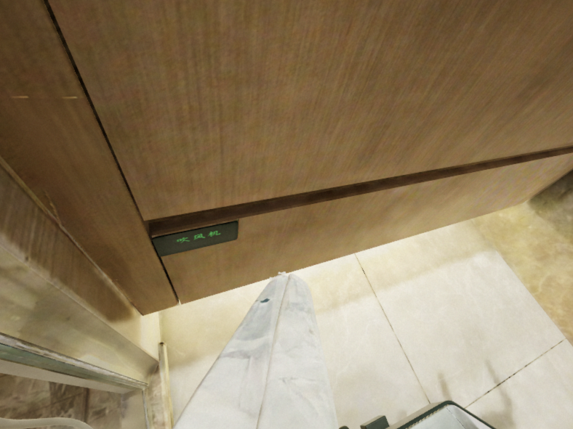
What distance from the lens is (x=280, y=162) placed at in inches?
11.90

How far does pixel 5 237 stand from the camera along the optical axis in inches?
8.26

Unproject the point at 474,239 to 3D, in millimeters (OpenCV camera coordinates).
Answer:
(754, 94, 1053)

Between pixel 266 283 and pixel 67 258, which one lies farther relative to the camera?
pixel 266 283

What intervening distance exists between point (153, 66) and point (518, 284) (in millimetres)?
1278

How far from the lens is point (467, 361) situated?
796 mm

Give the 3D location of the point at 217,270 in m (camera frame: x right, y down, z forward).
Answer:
(-0.112, 0.091, 0.487)

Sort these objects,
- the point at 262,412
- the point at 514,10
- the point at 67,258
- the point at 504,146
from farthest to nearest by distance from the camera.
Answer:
1. the point at 504,146
2. the point at 67,258
3. the point at 514,10
4. the point at 262,412

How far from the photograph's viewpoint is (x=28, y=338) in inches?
10.17

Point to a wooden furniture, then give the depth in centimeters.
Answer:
(276, 235), 45.1 centimeters

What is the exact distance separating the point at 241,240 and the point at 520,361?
962 millimetres

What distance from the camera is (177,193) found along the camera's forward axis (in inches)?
11.50

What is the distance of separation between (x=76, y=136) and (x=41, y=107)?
0.026m

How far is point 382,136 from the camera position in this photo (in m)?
0.319

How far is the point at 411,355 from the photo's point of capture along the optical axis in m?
0.784

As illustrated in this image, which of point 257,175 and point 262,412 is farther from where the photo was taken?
point 257,175

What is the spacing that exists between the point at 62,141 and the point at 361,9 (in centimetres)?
23.3

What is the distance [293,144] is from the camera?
0.283 metres
